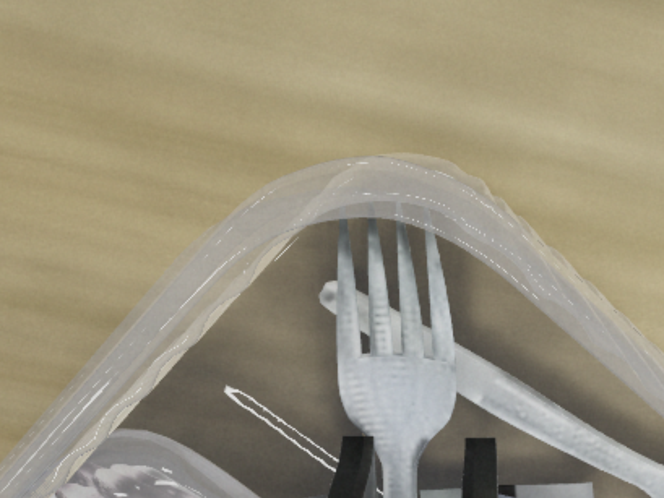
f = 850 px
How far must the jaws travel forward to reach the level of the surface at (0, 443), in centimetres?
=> 0.8 cm
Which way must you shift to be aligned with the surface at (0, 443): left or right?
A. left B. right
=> A.
